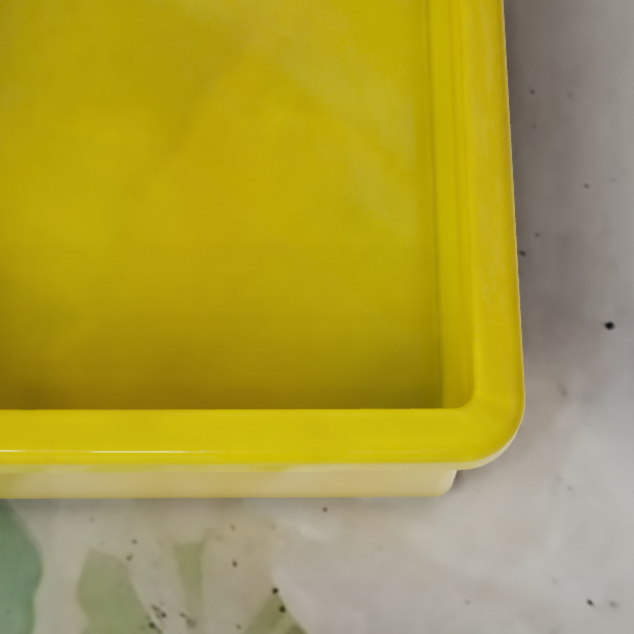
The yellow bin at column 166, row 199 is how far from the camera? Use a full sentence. The depth of the yellow bin at column 166, row 199 is 42.4 cm.
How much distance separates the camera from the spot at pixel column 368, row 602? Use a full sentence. Judging by eye, the spot at pixel column 368, row 602 is 38.7 cm from the camera.
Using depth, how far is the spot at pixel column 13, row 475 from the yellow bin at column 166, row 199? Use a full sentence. The vector from the spot at pixel column 13, row 475 to the yellow bin at column 166, row 199 has a length of 9.4 cm.
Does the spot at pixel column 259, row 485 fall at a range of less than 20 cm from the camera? nope
